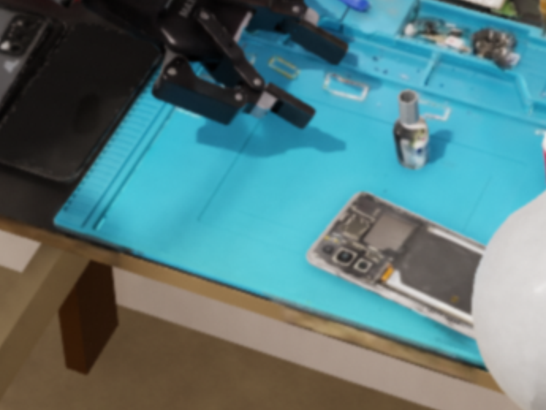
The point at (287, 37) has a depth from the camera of 1.7 metres.
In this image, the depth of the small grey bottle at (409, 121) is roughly 1.6 metres.
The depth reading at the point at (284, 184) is 1.6 metres.
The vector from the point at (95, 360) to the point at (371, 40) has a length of 0.9 metres.
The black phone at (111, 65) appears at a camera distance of 1.7 metres.
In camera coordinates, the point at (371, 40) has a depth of 1.7 metres.
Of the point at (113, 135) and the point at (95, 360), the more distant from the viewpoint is the point at (95, 360).
